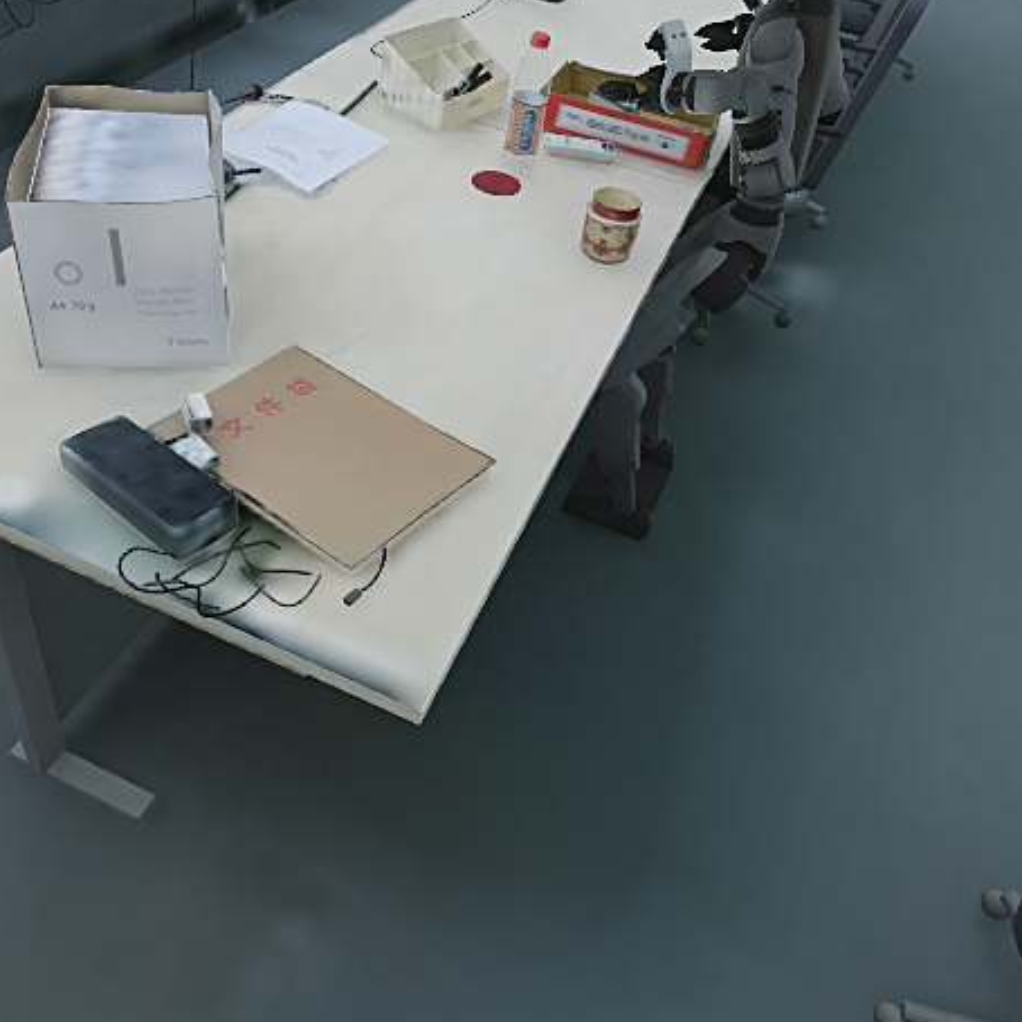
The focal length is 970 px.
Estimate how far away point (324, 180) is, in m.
1.629
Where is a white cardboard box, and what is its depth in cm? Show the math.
Location: (111, 302)
Edge pixels: (11, 231), (224, 222)
Size in the image = sqrt((224 - 11)^2 + (231 - 222)^2) = 213 px
True size ≈ 23.4 cm
Depth = focal length * true size / size in the image = 970 * 23.4 / 213 = 106.6 cm
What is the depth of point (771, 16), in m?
1.522
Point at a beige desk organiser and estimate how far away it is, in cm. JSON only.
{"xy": [412, 57], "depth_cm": 189.9}
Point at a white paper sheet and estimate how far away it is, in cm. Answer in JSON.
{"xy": [322, 149], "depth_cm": 170.2}
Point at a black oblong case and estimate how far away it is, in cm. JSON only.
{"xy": [171, 479], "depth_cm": 103.9}
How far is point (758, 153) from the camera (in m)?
1.433
